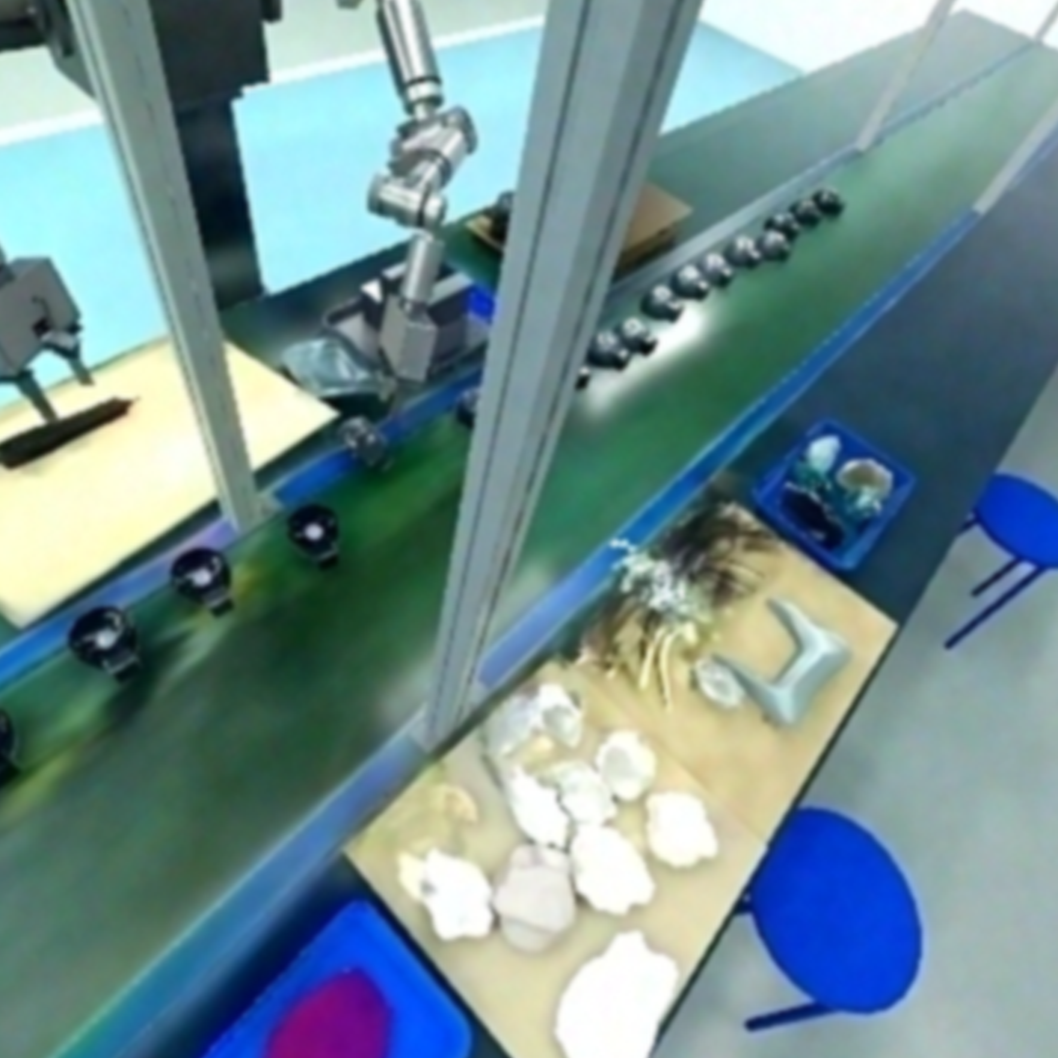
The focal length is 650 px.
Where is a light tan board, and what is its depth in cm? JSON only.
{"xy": [505, 1006], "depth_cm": 71.2}
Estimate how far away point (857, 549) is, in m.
1.141
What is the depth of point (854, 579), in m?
1.141
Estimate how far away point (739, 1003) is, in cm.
142.9
